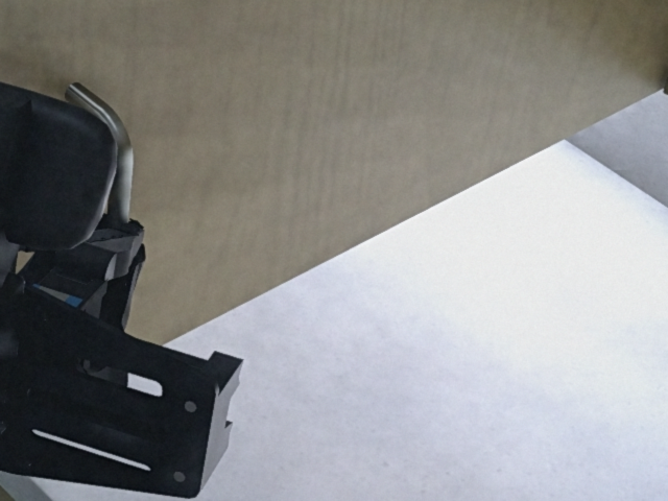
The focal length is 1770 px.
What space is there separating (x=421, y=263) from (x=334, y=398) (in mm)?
171

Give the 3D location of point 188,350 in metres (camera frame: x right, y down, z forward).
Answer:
(-0.101, 0.069, 1.226)

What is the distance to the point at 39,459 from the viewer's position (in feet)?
1.75

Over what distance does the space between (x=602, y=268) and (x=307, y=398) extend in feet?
0.95

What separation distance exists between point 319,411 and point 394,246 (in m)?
0.20

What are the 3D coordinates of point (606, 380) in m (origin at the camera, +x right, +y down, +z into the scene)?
(0.194, 0.093, 1.261)

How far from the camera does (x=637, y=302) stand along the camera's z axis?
1336 mm

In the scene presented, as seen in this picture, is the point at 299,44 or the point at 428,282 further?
the point at 428,282

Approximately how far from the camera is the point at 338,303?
1.29 meters

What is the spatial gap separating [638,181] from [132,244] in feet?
3.06

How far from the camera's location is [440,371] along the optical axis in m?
1.25

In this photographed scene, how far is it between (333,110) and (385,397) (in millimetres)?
509

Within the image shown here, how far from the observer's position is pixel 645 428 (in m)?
1.23

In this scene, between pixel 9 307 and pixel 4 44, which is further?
pixel 4 44

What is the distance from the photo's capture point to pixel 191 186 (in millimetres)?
690

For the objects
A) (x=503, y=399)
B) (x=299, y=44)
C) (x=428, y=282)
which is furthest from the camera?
(x=428, y=282)

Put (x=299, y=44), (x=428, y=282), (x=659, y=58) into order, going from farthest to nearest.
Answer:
(x=428, y=282), (x=659, y=58), (x=299, y=44)

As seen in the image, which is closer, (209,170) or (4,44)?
(4,44)

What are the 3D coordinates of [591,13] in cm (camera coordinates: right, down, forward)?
(12.3, -11.4, 84.9)

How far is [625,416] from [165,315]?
58.4 cm

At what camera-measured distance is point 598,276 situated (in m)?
1.35

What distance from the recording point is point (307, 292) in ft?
4.24

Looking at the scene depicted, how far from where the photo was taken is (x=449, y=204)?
1402mm
